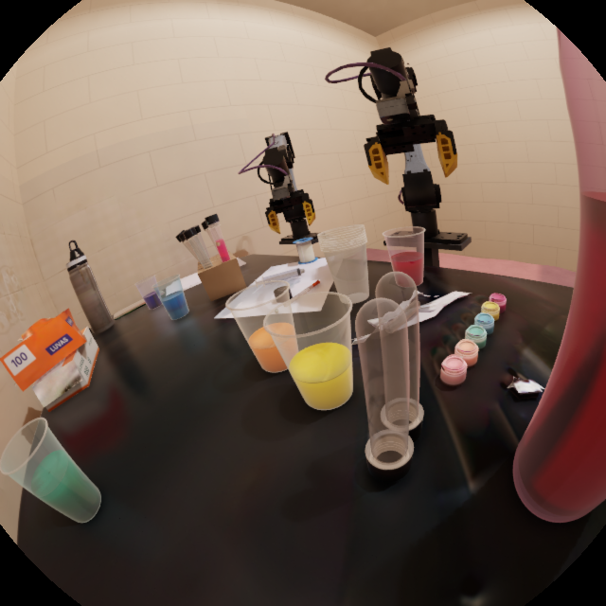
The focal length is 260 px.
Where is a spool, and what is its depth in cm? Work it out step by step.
Pixel: (304, 248)
Edges: (302, 238), (308, 263)
Apparent span = √((308 - 302)² + (263 - 238)²) = 26 px
Real span ≈ 7.0 cm
Depth = focal length · real span / apparent span = 260 · 7.0 / 26 = 70.0 cm
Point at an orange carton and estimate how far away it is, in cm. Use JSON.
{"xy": [59, 333], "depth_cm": 31.0}
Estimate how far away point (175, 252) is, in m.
1.085
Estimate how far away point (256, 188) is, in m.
1.276
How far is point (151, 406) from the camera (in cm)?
26.1
